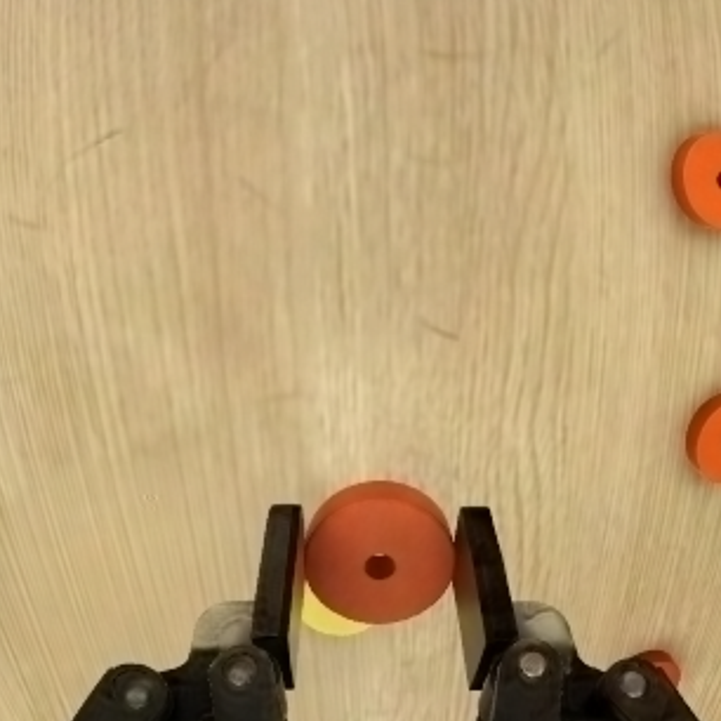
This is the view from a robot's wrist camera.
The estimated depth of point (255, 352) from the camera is 8.1 in.
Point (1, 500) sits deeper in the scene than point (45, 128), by 1.3 in.
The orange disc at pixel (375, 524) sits 5.2 in from the camera.
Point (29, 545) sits 8.8 in from the camera.
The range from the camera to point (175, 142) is 7.4 in.
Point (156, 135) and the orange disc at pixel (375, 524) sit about 5.7 in from each other.
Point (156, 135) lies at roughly 7.4 in from the camera.
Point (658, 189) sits 7.6 in from the camera.
